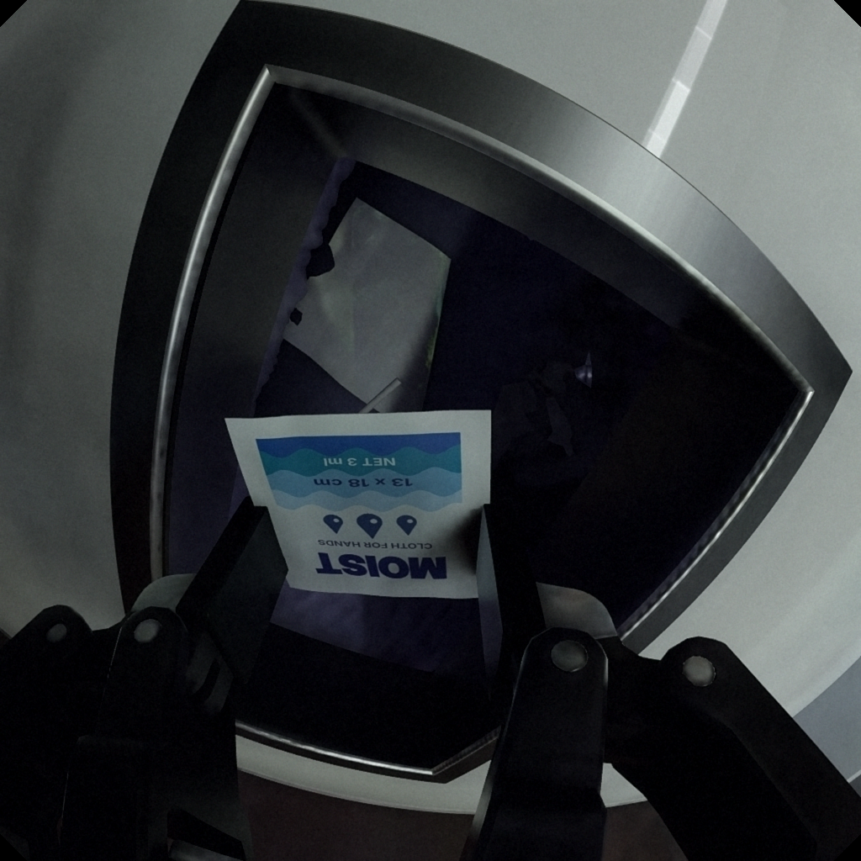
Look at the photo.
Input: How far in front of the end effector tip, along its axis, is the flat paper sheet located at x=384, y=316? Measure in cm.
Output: 35.1 cm
